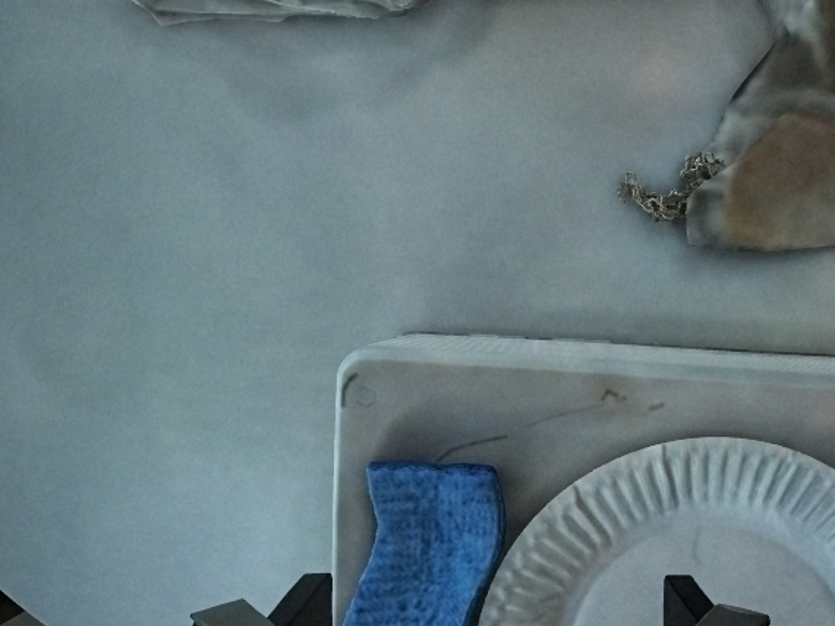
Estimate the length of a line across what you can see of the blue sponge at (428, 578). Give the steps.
True size ≈ 5.7 cm
Edges: (364, 569), (484, 587)
Size in pixels = √((484 - 364)² + (587 - 569)²) = 121 px
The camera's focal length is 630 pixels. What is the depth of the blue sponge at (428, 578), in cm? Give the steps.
Distance from the camera = focal length × true size / size in pixels = 630 × 5.7 / 121 = 29.7 cm
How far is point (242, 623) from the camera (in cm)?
10.9
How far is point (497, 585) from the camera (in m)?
0.29
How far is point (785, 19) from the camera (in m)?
0.42
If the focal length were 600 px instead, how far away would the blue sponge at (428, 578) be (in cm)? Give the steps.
Distance from the camera = focal length × true size / size in pixels = 600 × 5.7 / 121 = 28.3 cm
